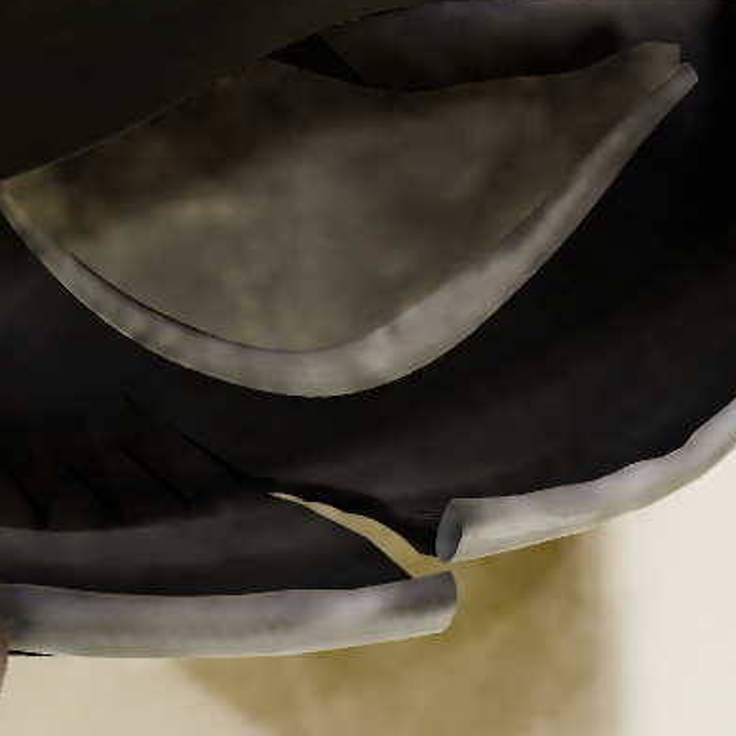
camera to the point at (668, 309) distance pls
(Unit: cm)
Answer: 24.9
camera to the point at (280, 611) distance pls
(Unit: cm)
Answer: 15.2
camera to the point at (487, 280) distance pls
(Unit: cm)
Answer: 22.3
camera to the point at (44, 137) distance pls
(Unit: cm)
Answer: 12.7
